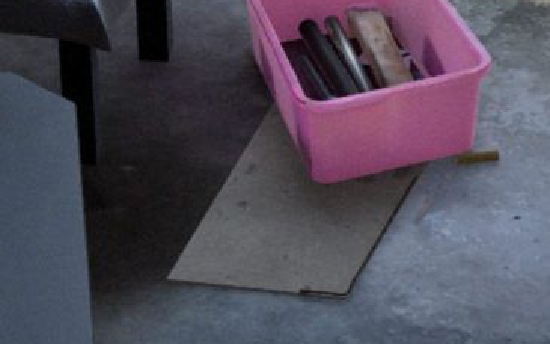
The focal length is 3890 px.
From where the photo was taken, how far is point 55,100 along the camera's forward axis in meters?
3.824

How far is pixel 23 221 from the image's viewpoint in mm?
3662

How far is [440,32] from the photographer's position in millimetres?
4195

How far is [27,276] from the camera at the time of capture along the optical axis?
3.591 meters

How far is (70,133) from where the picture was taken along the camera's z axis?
3.777m

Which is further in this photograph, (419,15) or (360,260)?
(419,15)

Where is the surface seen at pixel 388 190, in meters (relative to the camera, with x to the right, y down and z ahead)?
(0.119, 0.020, 4.092)

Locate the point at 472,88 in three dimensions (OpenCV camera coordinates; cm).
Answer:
(20.7, -8.8, 409.2)

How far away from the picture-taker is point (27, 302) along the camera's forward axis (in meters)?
3.560

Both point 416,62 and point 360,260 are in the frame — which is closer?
point 360,260

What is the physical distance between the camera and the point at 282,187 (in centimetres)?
410.0

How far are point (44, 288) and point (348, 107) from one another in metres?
0.569

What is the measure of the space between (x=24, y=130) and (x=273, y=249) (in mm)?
354

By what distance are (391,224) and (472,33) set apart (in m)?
0.233

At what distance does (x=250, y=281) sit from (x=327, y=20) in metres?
0.453

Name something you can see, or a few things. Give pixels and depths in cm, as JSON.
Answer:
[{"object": "brown cardboard sheet", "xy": [291, 240], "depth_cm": 402.4}]

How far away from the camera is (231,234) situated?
4035mm
